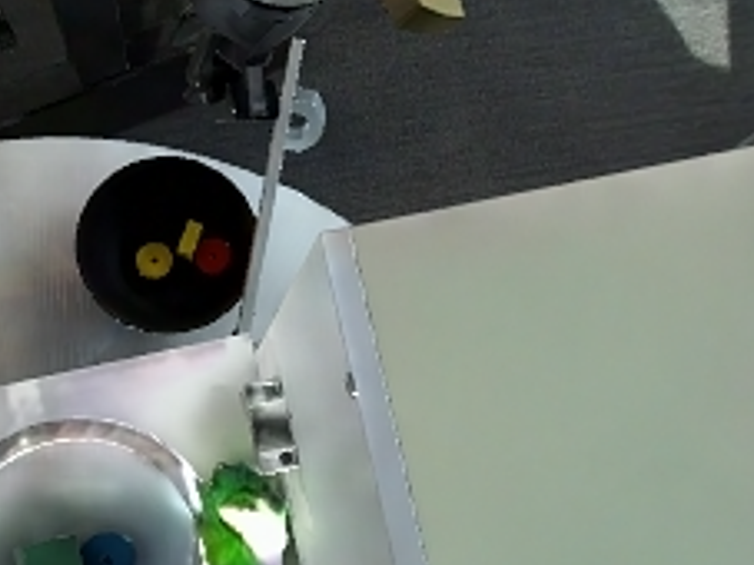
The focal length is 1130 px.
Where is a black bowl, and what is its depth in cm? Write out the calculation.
Pixel: (111, 214)
Edges: (166, 156), (166, 334)
Size in pixels = 334 - 156 = 178 px
Actual size ≈ 17.3 cm
Distance from the camera = focal length * actual size / size in pixels = 1130 * 17.3 / 178 = 109.8 cm
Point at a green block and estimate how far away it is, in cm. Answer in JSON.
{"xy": [44, 560], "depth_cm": 67.1}
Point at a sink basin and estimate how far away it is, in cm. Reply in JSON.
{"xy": [114, 483], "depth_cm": 70.7}
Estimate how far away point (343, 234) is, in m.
0.323
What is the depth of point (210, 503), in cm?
64.0
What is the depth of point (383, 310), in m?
0.322
